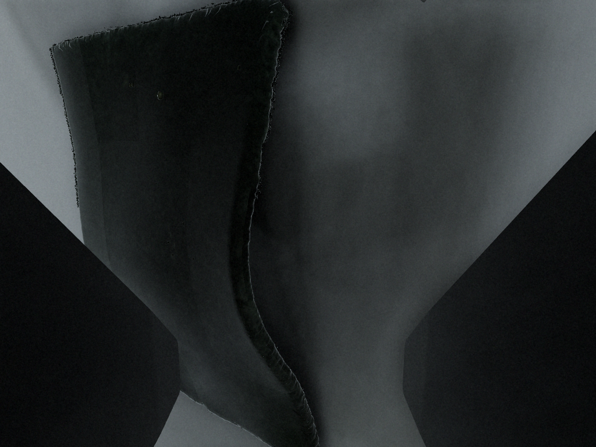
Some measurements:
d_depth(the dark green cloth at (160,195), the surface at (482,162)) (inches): 1.8
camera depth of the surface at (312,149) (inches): 4.4
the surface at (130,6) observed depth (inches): 5.6
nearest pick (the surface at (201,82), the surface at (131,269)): surface at (201,82)
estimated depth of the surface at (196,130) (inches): 4.6
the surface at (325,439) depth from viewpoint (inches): 5.5
